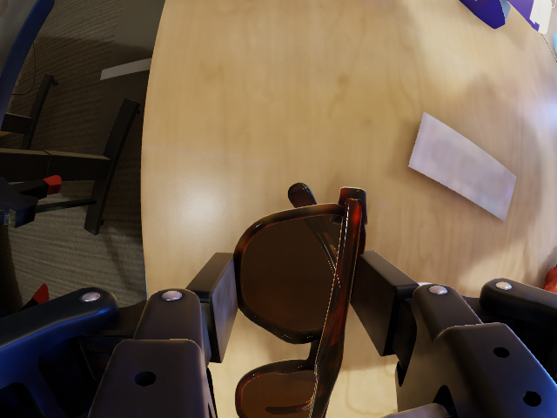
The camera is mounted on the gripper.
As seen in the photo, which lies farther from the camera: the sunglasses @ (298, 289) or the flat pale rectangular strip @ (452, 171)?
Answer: flat pale rectangular strip
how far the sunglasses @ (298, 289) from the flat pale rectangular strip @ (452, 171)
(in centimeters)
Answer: 11
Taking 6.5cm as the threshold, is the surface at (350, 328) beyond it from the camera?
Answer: Yes.
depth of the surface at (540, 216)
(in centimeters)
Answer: 13
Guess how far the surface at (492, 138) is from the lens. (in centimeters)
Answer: 12
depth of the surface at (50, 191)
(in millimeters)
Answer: 225
